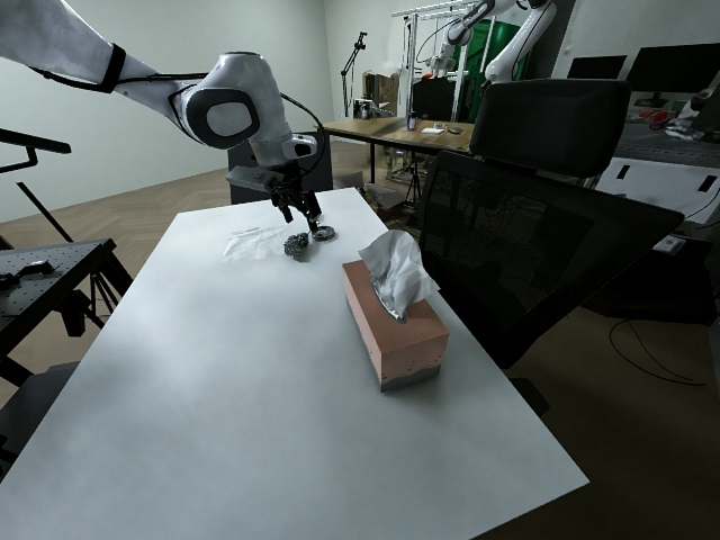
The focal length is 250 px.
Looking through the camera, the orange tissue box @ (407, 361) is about 41 cm away.
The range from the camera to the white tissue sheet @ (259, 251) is 83 cm.
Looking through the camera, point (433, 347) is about 41 cm away.
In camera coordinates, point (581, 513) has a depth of 81 cm.
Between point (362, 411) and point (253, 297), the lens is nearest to point (362, 411).
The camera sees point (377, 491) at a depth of 34 cm.
